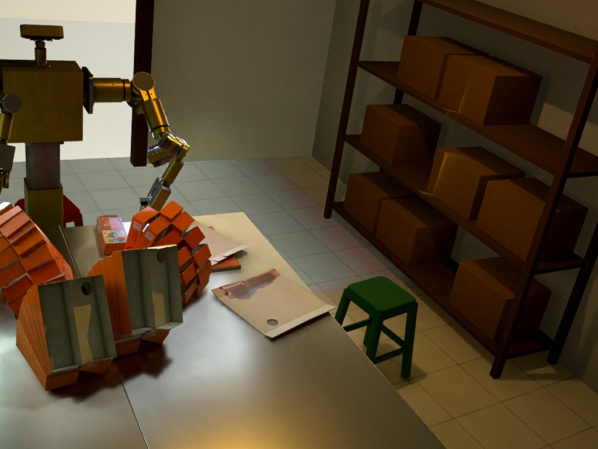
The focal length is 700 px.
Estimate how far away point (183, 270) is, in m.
2.486
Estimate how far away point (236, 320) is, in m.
2.443
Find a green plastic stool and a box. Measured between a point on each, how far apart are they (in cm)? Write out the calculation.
Green plastic stool: at (367, 294), depth ≈ 324.3 cm
Box: at (142, 280), depth ≈ 214.9 cm
Offset in the image plane ≈ 81.0 cm
Depth offset = 324.3 − 214.9 = 109.4 cm
Total distance = √(offset in the image plane² + depth offset²) = √(81.0² + 109.4²) = 136.1 cm
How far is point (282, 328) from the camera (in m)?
2.420
